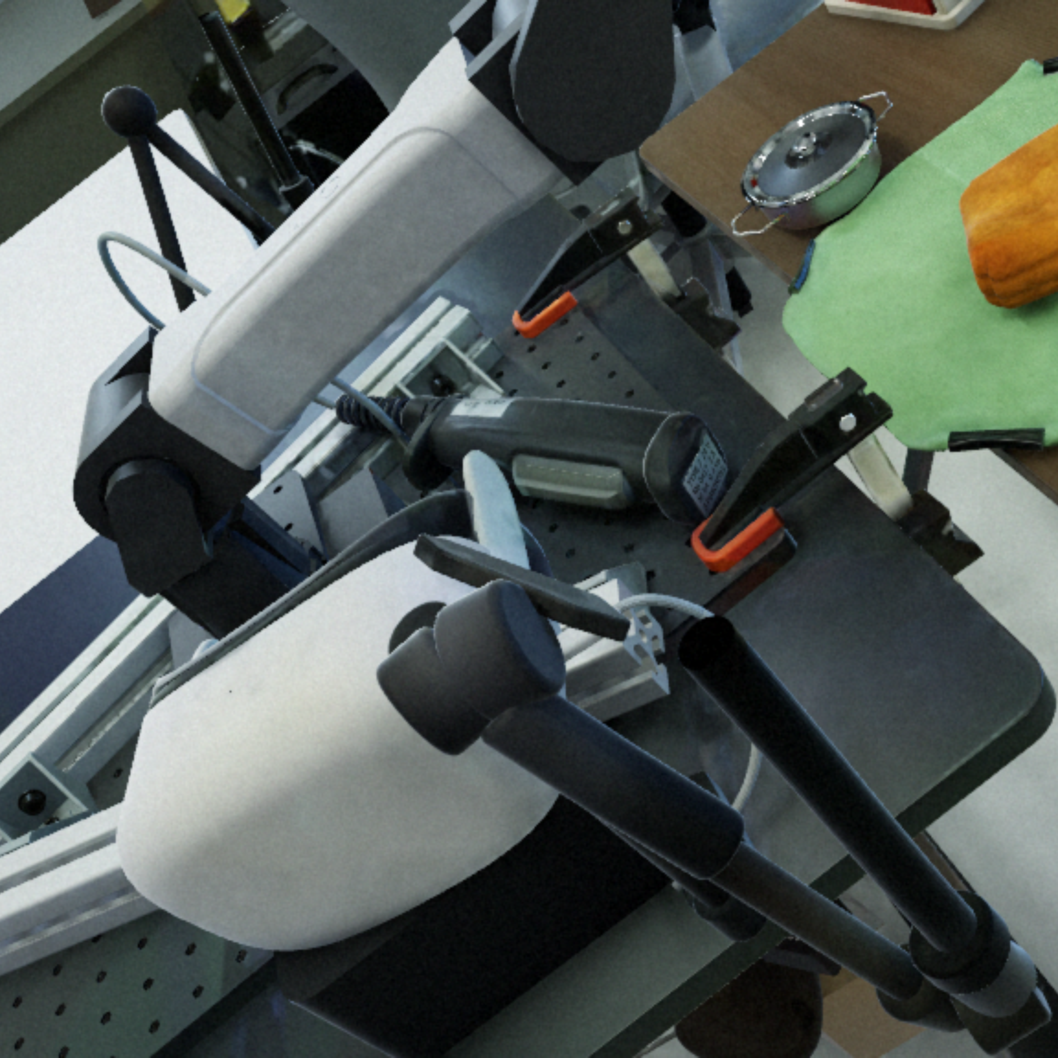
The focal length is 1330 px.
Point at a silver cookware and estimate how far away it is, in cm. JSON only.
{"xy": [820, 149], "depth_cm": 88.1}
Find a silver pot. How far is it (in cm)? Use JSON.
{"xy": [845, 195], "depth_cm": 86.8}
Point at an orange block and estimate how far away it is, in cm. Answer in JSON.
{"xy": [1051, 234], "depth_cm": 69.8}
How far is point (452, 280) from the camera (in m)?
0.927
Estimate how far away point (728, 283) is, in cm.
200.2
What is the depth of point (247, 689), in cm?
44.5
